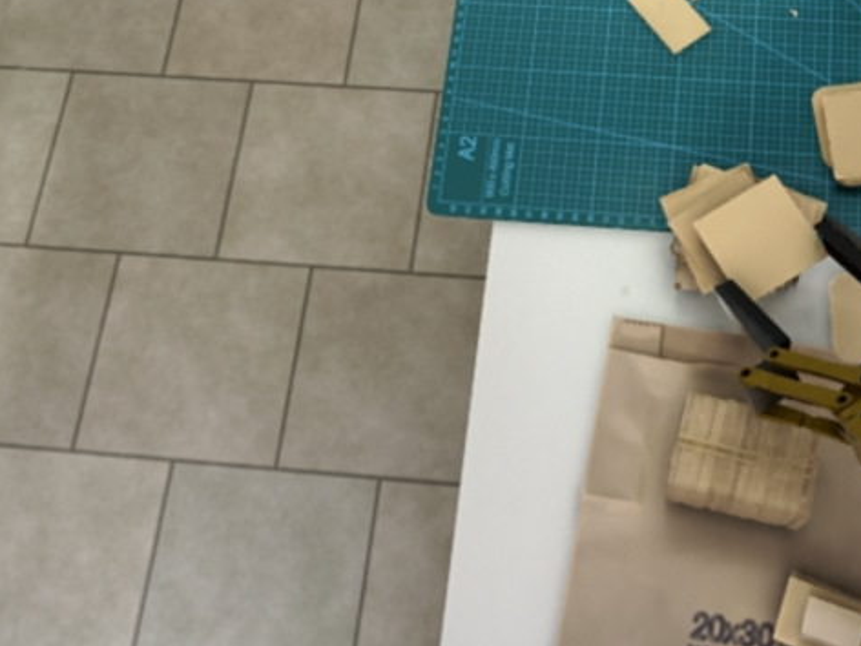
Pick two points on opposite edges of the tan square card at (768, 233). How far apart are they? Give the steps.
True size ≈ 5.9 cm
Endpoints: (718, 265), (802, 213)
Apparent size = √((802 − 718)² + (265 − 213)²) = 99 px
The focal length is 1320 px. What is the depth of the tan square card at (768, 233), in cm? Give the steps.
Depth = focal length × true size ÷ apparent size = 1320 × 5.9 ÷ 99 = 78.7 cm
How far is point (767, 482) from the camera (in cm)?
72.7
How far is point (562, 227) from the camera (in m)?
0.855
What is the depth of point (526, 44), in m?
0.907
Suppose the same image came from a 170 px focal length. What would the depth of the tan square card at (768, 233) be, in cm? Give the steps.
Depth = focal length × true size ÷ apparent size = 170 × 5.9 ÷ 99 = 10.1 cm
